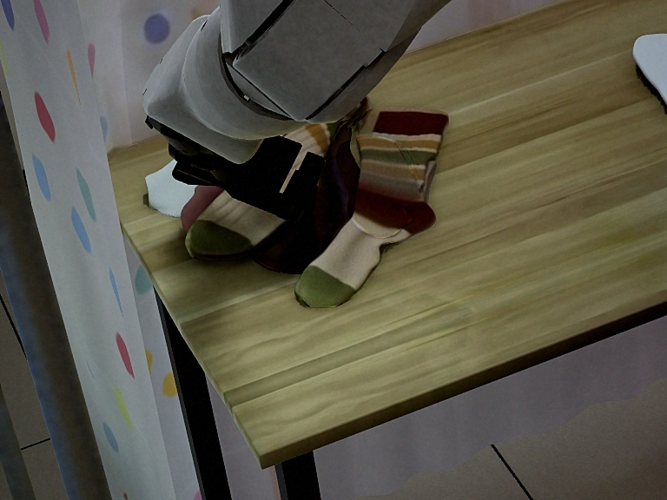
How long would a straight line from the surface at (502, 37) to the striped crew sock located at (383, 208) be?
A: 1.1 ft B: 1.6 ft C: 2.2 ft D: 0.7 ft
A

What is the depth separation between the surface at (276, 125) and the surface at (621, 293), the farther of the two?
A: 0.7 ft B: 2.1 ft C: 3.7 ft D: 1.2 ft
D

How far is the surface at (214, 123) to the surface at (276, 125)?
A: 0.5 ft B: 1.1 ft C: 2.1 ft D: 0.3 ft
D

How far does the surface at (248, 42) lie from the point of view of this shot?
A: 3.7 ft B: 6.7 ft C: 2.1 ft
A

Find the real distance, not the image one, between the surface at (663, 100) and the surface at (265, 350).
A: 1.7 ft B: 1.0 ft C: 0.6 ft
A

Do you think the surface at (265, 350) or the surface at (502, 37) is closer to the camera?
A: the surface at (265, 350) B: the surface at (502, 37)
A

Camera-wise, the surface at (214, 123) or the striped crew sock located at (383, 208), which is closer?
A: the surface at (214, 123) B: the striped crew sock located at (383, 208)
A

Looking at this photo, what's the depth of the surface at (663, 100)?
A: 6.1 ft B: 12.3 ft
A

